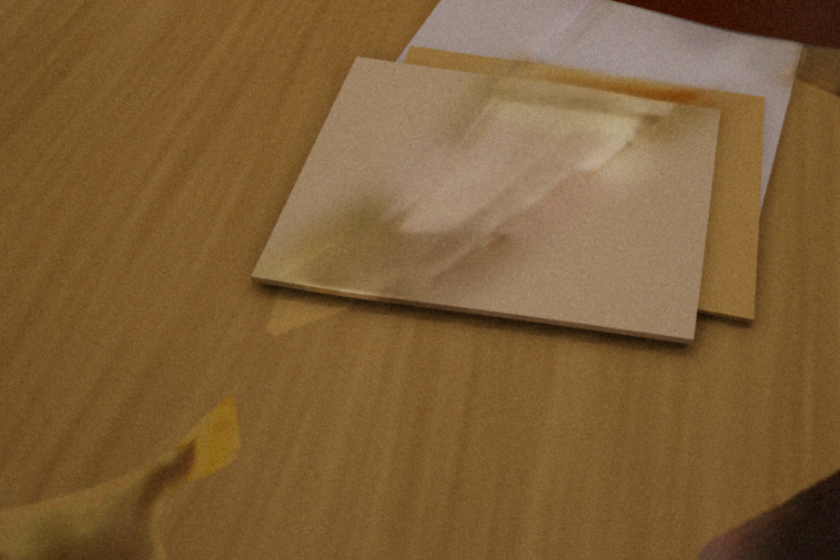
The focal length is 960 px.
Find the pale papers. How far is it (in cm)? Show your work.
Pixel: (541, 122)
Edges: (325, 119), (763, 198)
Apparent span = sqrt((763 - 325)**2 + (198 - 119)**2) = 445 px
Physical span ~ 16.6 cm
Distance from the camera = focal length * physical span / apparent span = 960 * 16.6 / 445 = 35.8 cm
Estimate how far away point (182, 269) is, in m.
0.331
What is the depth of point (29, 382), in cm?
30.1
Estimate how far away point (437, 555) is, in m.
0.262
